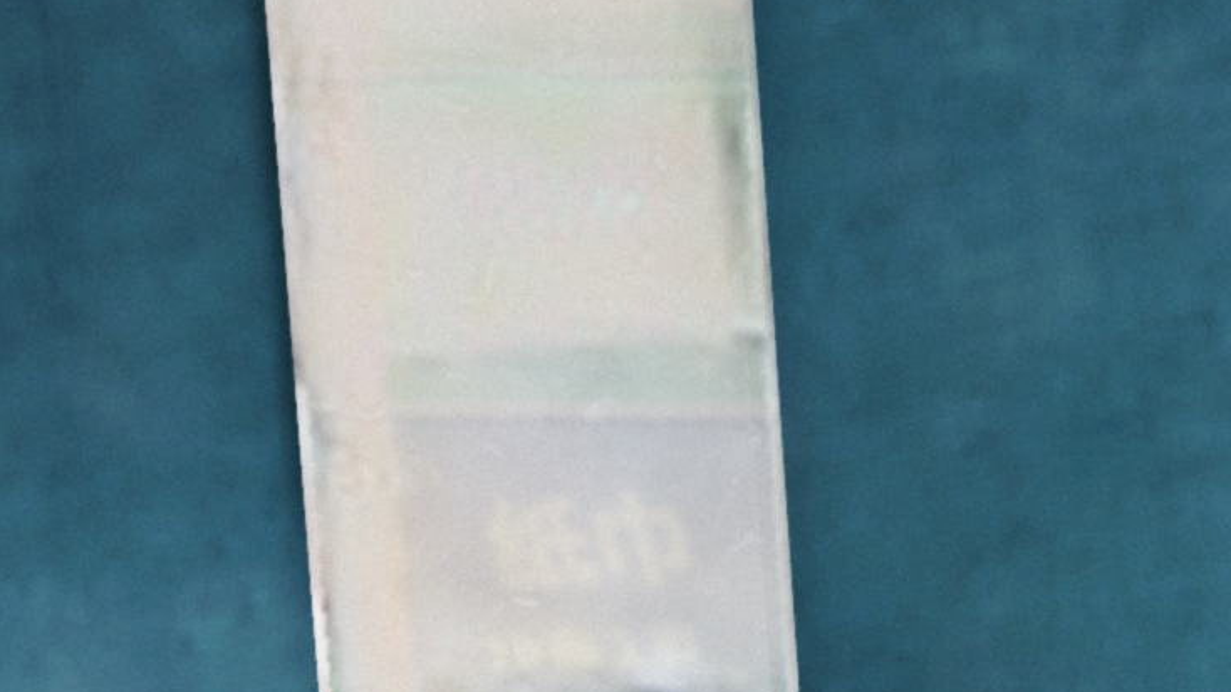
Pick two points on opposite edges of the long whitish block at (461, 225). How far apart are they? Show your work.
True size ≈ 7.6 cm
Endpoints: (283, 237), (766, 205)
Size in the image = √((766 − 283)² + (237 − 205)²) = 484 px
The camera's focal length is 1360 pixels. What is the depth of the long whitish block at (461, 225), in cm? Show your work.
Distance = focal length × true size / size in the image = 1360 × 7.6 / 484 = 21.4 cm
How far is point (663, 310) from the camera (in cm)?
21.3
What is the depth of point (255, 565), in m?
0.263
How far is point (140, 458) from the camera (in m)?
0.263
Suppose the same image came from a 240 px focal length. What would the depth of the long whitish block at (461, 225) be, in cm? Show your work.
Distance = focal length × true size / size in the image = 240 × 7.6 / 484 = 3.8 cm
